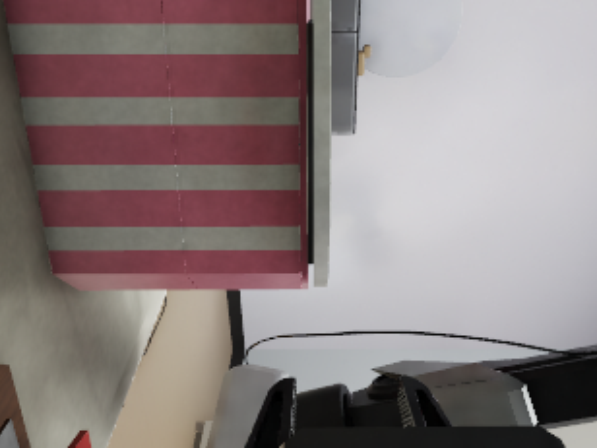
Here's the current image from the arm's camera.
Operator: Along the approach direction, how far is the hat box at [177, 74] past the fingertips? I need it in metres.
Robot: 0.119 metres
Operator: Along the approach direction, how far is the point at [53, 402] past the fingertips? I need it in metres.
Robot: 0.110 metres
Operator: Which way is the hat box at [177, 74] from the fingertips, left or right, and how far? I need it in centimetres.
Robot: 7.7 centimetres to the left
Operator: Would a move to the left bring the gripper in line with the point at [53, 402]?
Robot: yes
